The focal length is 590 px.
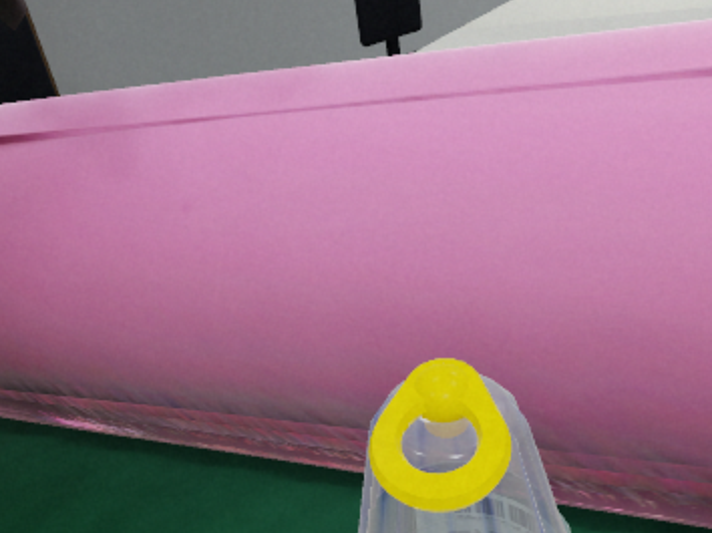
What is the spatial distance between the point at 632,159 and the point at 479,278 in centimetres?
3.6

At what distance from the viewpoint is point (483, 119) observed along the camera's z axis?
0.13m

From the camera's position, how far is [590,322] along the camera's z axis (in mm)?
103

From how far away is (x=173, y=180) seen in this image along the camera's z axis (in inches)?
5.78

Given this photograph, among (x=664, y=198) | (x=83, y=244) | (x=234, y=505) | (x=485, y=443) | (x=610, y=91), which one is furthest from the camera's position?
(x=234, y=505)

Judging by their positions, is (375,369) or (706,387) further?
(375,369)

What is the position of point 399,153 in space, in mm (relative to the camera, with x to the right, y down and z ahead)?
(9, -24, 127)

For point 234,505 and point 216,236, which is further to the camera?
point 234,505

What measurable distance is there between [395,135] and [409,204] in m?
0.02

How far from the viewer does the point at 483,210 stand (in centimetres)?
11.3

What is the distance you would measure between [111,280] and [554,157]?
0.340 ft

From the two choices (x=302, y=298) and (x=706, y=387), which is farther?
(x=302, y=298)

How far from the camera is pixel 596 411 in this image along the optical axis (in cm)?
10.7

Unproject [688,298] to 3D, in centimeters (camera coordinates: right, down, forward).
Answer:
(5.6, 0.5, 9.7)

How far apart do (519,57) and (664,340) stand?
0.253 ft

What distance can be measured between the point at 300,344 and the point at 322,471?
83mm

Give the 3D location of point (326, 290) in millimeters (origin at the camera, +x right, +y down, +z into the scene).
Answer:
(-6, 5, 122)

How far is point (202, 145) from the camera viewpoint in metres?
0.15

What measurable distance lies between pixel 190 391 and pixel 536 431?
7.9cm

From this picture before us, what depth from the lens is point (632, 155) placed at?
0.355 feet

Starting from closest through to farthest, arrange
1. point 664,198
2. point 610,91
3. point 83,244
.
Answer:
point 664,198, point 610,91, point 83,244

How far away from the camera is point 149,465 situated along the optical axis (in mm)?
208

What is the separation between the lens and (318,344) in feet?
0.41
